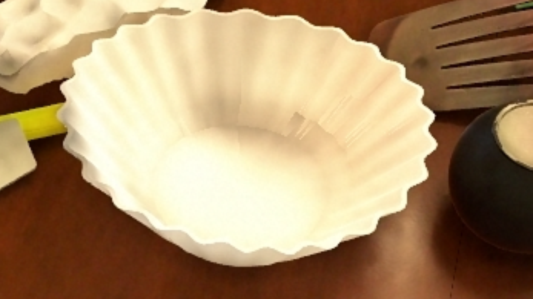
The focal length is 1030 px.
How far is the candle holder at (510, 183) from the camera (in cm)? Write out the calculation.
Real span ≈ 6.6 cm
Opposite edges: (515, 101), (515, 253)
Span in pixels = 253 − 101 = 152 px
Distance from the camera = focal length × real span / span in pixels = 1030 × 6.6 / 152 = 44.7 cm
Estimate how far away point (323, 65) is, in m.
0.49
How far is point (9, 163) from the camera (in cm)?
48.9
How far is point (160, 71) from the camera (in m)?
0.49
